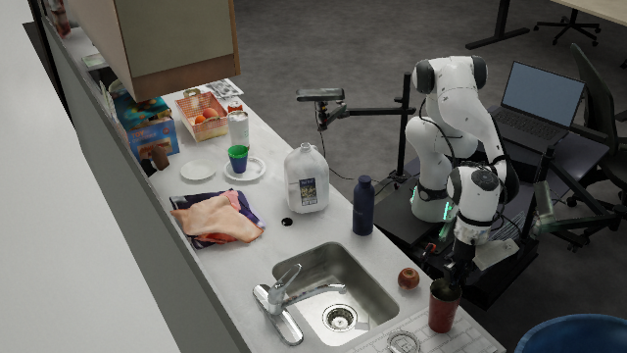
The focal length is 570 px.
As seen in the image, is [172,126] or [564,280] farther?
[564,280]

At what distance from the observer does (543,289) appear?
9.524 ft

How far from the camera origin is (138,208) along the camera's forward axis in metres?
2.30

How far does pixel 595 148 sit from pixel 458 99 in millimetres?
1404

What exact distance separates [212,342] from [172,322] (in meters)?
0.81

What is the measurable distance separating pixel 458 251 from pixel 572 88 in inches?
53.23

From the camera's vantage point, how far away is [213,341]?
1.75m

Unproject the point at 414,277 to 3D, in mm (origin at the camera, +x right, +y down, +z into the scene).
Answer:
(307, 304, 1717)

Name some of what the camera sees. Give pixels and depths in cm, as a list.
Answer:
- tap handle (275,299): 161.3 cm
- white translucent plastic jug (303,181): 196.2 cm
- white saucer (191,172): 227.4 cm
- beige cloth (201,222): 192.5 cm
- open laptop computer (528,91): 258.1 cm
- red checkered food basket (207,129): 243.9 cm

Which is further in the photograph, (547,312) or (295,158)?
(547,312)

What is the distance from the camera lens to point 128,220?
2.76 m

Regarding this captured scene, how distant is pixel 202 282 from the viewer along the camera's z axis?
1.64 metres

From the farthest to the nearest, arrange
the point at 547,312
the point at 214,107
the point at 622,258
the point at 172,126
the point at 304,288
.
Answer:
the point at 622,258, the point at 547,312, the point at 214,107, the point at 172,126, the point at 304,288

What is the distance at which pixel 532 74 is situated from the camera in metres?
2.55

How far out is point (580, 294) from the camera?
287.2 cm

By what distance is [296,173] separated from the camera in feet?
6.41

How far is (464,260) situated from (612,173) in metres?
1.83

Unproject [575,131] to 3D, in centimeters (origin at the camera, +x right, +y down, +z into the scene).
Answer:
(129.4, -22.0, 279.9)
